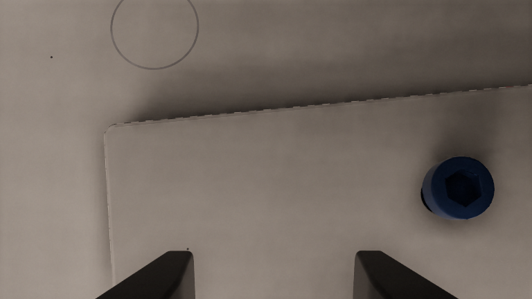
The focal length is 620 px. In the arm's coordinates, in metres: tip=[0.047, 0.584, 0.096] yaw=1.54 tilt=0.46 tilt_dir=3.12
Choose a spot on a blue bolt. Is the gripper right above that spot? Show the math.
Blue bolt: pixel (445, 197)
Spot straight below the gripper: (272, 271)
Error right in the image ≈ 0.035 m
Error up in the image ≈ 0.016 m
Image right, in the arm's axes = (cos(yaw), sin(yaw)) = (cos(1.54), sin(1.54)) = (0.031, 1.000)
Image up, in the arm's axes = (-sin(yaw), cos(yaw)) = (-1.000, 0.031)
Move = error right × image right + error up × image up = 0.035 × (0.031, 1.000) + 0.016 × (-1.000, 0.031) = (-0.015, 0.035) m
New position = tip + move = (0.047, 0.584) + (-0.015, 0.035) = (0.032, 0.619) m
Length of the move = √((-0.015)² + 0.035²) = 0.038 m
Lined up (within 0.02 m)? 0.038 ≥ 0.02, so no
